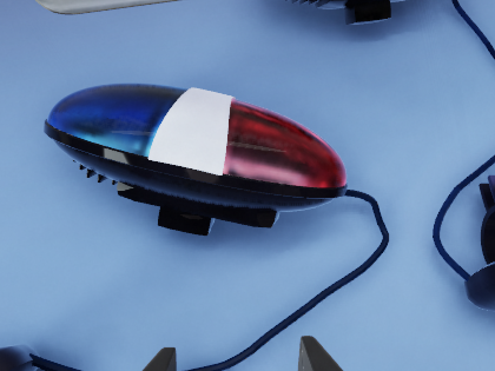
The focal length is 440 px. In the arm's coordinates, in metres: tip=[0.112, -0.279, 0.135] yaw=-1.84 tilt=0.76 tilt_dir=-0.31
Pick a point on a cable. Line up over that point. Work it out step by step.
Cable: at (456, 187)
Where the gripper would land: (231, 361)
Offset right in the picture ≈ 0.096 m
Offset up in the picture ≈ 0.068 m
Picture right, in the arm's axes = (cos(yaw), sin(yaw)) = (cos(-1.84), sin(-1.84)) = (-0.266, -0.964)
Picture up, in the arm's axes = (-sin(yaw), cos(yaw)) = (0.964, -0.266)
Move = offset right · picture right + offset up · picture up = 0.096 · (-0.266, -0.964) + 0.068 · (0.964, -0.266) = (0.040, -0.111) m
New position = tip + move = (0.112, -0.279) + (0.040, -0.111) = (0.152, -0.390) m
Distance to move = √(0.040² + (-0.111)²) = 0.118 m
Lined up before moving (within 0.02 m)? 0.118 ≥ 0.02, so no
